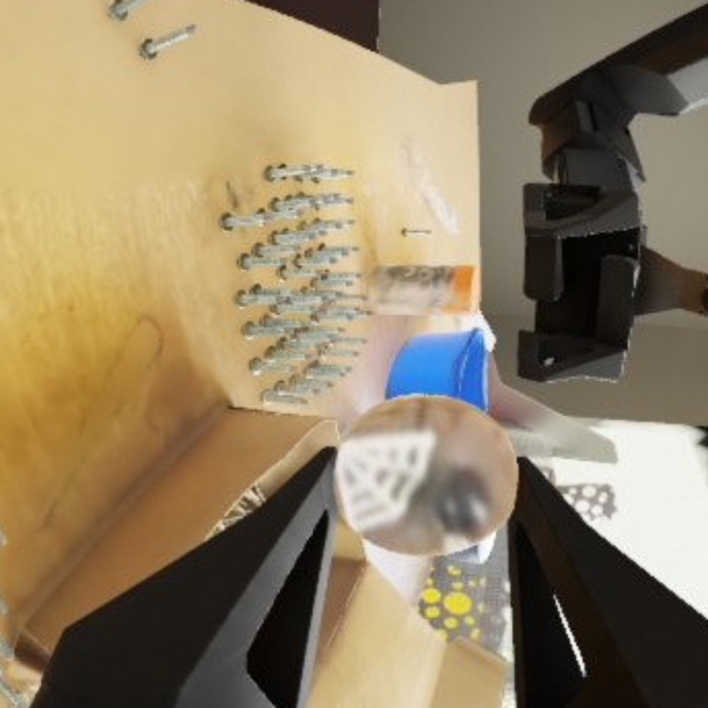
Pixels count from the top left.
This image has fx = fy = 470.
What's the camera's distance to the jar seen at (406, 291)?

around 0.521 m

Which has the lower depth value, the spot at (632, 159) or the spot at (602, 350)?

the spot at (602, 350)

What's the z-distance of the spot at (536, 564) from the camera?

around 0.089 m

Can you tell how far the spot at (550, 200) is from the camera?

around 0.231 m

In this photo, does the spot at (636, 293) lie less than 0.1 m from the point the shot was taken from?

no

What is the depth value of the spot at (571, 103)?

around 0.447 m

